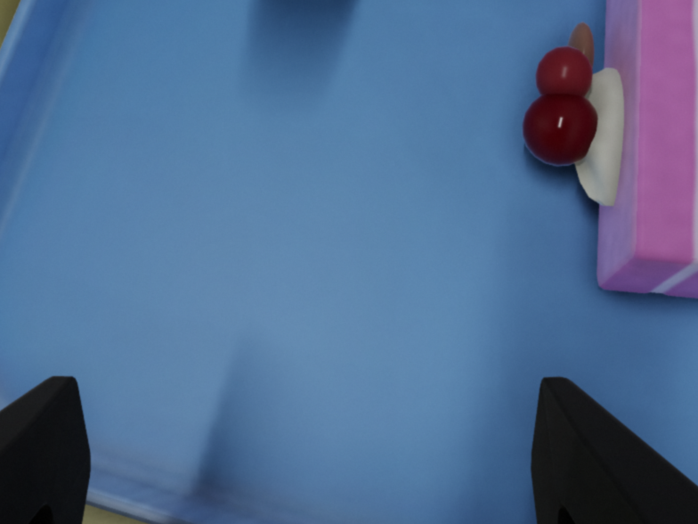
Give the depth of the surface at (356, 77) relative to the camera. Roughly 192 mm from the viewpoint.
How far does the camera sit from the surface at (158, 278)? Close to 183 mm.
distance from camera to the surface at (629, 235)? Roughly 160 mm from the viewpoint.
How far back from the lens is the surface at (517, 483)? It's 174 mm away.
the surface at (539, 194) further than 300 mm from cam no
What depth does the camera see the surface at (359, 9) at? 195 mm from the camera.
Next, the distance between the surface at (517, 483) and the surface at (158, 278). That's roughly 74 mm.
